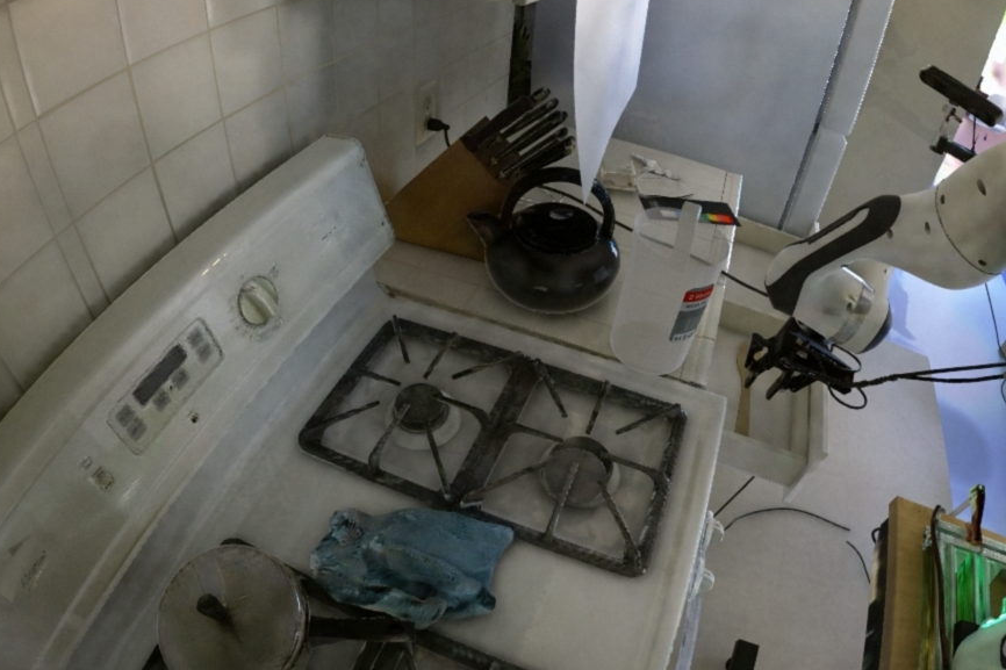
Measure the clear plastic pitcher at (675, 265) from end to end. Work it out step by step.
Actual size: about 24.7 cm
Edges: (651, 375), (689, 202)
Size in pixels = sqrt((689 - 651)^2 + (375 - 202)^2) = 177 px
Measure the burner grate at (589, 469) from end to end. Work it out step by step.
Actual size: about 23.1 cm
Edges: (490, 436), (669, 496)
Size in pixels = sqrt((669 - 490)^2 + (496 - 436)^2) = 189 px
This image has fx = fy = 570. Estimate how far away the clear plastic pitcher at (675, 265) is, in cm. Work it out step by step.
Distance from the camera = focal length * actual size / size in pixels = 570 * 24.7 / 177 = 79.5 cm
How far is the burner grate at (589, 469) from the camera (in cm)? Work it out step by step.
Distance from the camera = focal length * actual size / size in pixels = 570 * 23.1 / 189 = 69.7 cm
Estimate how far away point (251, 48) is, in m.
0.531
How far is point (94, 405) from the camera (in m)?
0.396
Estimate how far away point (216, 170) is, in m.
0.566
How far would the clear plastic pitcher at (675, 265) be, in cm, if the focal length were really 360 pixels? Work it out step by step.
Distance from the camera = focal length * actual size / size in pixels = 360 * 24.7 / 177 = 50.2 cm
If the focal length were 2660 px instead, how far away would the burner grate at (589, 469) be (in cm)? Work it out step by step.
Distance from the camera = focal length * actual size / size in pixels = 2660 * 23.1 / 189 = 325.1 cm
